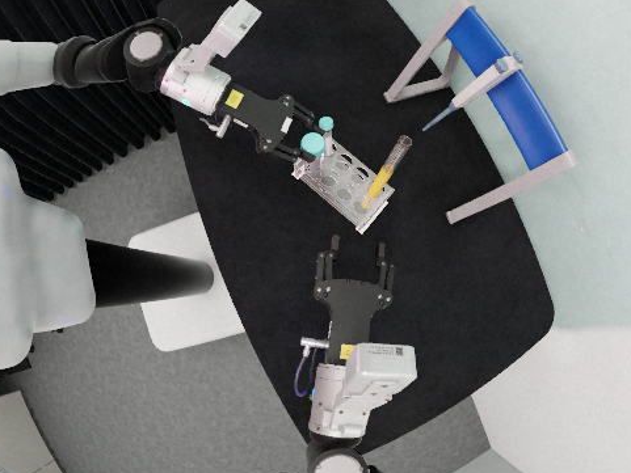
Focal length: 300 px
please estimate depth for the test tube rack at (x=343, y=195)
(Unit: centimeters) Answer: ~53.6 cm
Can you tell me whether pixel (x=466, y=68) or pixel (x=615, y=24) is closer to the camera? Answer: Pixel (x=615, y=24)
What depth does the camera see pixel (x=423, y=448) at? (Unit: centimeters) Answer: ~121.4 cm
